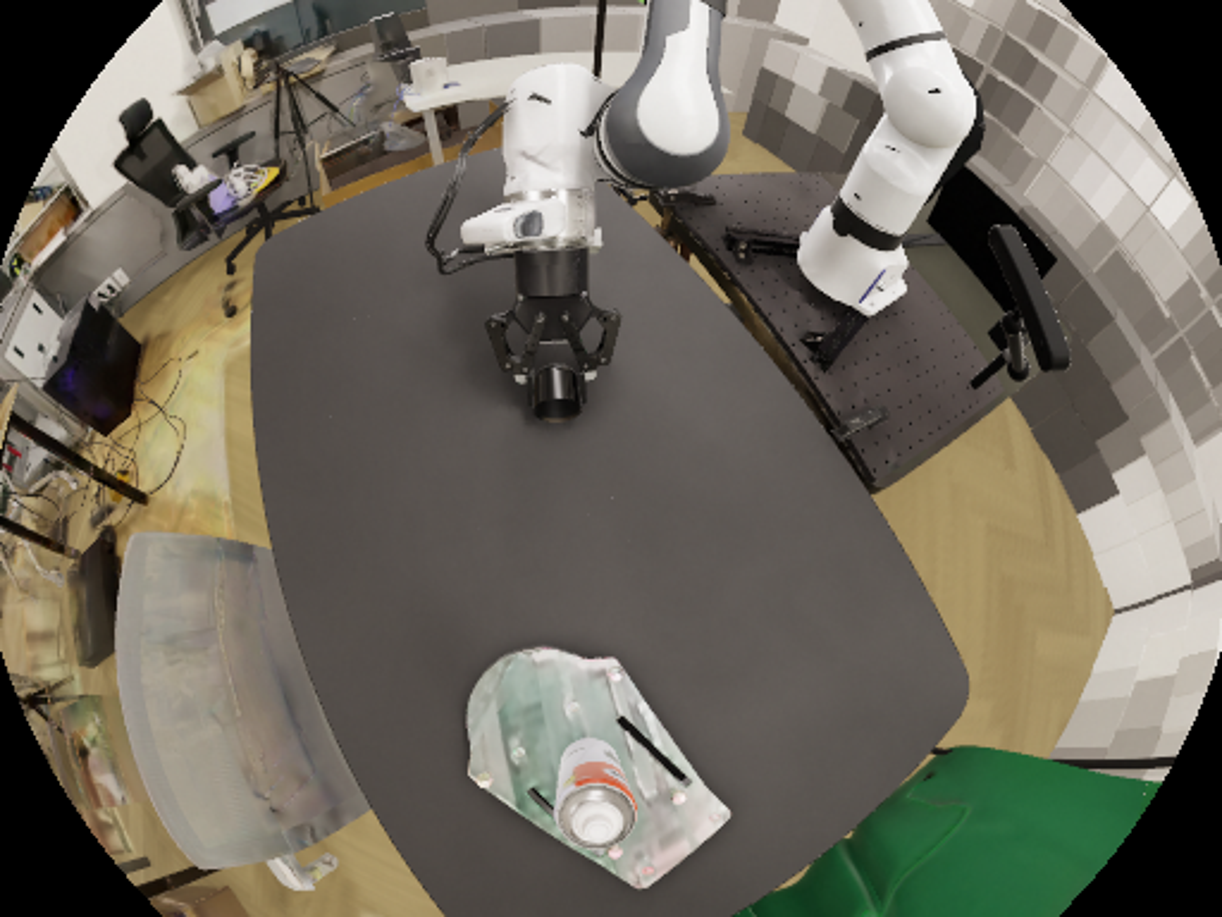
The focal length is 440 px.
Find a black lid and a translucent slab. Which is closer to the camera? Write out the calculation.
Black lid: at (564, 407), depth ≈ 50.4 cm
Translucent slab: at (502, 727), depth ≈ 34.8 cm
Depths: 34.8 < 50.4
Answer: translucent slab
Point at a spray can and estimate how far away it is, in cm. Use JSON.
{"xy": [590, 798], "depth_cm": 21.2}
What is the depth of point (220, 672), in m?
0.394
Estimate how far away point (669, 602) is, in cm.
43.0
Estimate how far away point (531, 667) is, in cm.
37.5
